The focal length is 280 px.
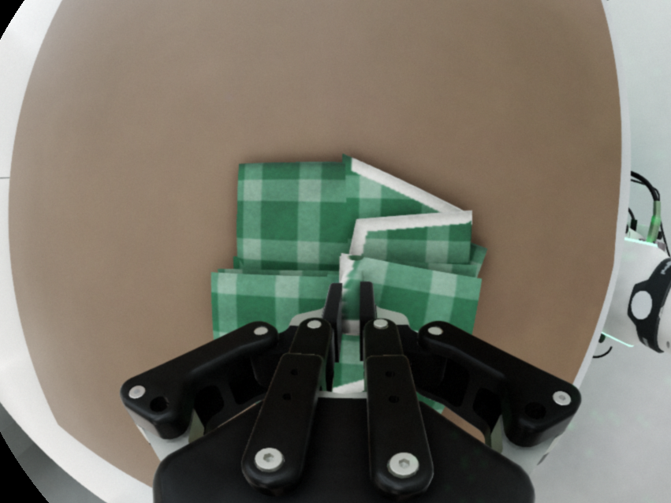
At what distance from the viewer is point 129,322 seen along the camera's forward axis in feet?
0.732

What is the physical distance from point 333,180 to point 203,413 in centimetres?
14.6

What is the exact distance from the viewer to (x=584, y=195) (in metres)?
0.171

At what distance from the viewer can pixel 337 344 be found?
10.8cm

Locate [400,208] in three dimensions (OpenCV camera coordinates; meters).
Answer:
(0.040, -0.027, 0.173)

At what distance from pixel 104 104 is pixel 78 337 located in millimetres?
268

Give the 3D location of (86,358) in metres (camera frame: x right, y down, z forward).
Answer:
(-0.316, 0.138, 0.243)

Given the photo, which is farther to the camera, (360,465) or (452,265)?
(452,265)

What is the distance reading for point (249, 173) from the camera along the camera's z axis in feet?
0.598

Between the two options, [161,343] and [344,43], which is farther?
[161,343]

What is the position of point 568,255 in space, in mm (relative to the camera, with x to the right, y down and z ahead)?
(194, 7, 181)

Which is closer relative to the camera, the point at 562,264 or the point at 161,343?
the point at 562,264

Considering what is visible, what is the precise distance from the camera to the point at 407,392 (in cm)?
6.0

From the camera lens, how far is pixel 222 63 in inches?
6.99

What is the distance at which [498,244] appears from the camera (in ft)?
0.606

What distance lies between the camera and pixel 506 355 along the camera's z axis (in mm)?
71

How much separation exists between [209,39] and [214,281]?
0.196m

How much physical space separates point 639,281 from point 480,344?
0.342 metres

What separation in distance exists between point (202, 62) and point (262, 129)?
0.089 m

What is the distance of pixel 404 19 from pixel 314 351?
0.752 ft

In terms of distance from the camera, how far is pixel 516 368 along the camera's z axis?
0.211 ft
